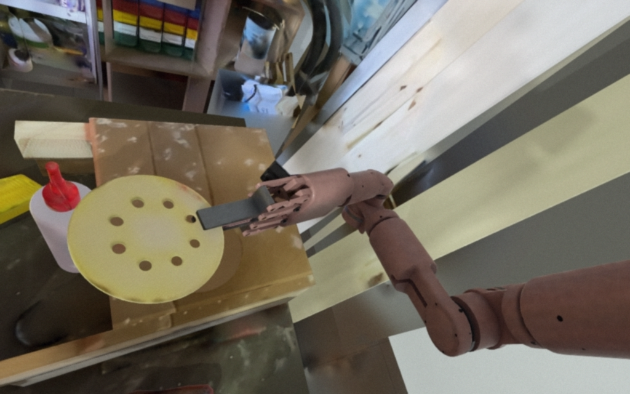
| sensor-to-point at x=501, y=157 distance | 77.6 centimeters |
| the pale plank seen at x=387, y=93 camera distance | 108.3 centimeters |
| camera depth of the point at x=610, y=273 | 23.8 centimeters |
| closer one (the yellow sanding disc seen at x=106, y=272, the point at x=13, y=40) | the yellow sanding disc seen at x=106, y=272 |
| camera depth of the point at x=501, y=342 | 36.2 centimeters |
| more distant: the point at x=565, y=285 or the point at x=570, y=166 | the point at x=570, y=166 |
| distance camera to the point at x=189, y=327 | 43.8 centimeters |
